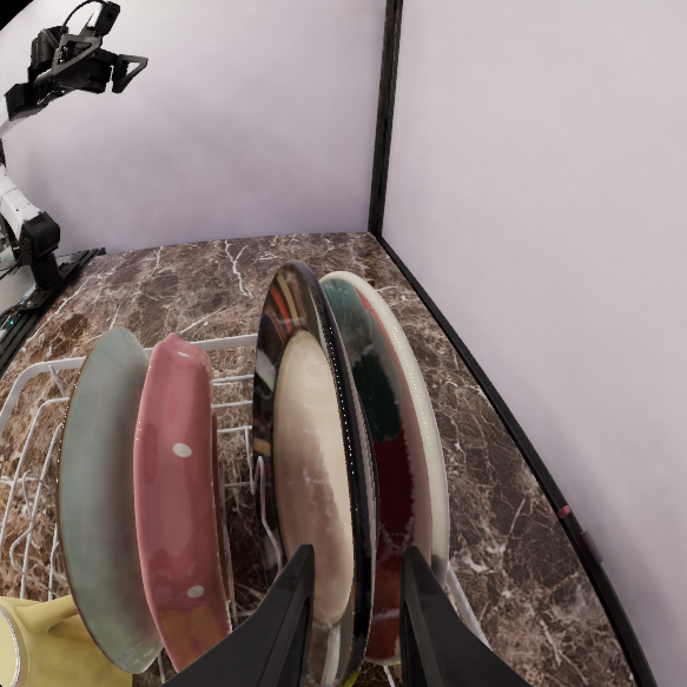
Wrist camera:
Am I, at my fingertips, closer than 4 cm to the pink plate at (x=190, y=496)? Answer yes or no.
no
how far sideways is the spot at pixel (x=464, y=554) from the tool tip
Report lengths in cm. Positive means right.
8.9
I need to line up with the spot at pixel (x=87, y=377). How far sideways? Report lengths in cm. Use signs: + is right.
-10.3
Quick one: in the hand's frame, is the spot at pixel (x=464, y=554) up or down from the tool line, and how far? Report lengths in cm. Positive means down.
15.9
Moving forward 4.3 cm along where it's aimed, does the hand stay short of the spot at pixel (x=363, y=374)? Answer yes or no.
yes
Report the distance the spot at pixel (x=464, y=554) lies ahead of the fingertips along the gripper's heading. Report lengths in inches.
4.6
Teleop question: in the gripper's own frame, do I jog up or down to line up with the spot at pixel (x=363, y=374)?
up
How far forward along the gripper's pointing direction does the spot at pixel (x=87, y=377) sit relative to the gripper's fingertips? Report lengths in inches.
1.1
